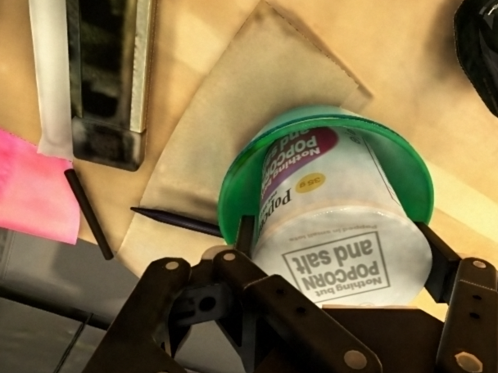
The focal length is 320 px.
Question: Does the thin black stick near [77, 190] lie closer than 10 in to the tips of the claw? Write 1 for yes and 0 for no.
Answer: 1

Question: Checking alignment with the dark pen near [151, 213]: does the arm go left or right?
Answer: Left.

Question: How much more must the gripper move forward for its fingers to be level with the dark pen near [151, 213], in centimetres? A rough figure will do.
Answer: Roughly 6 cm.

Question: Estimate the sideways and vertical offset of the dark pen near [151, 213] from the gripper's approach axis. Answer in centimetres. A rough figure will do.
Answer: 12 cm to the left, 2 cm down.

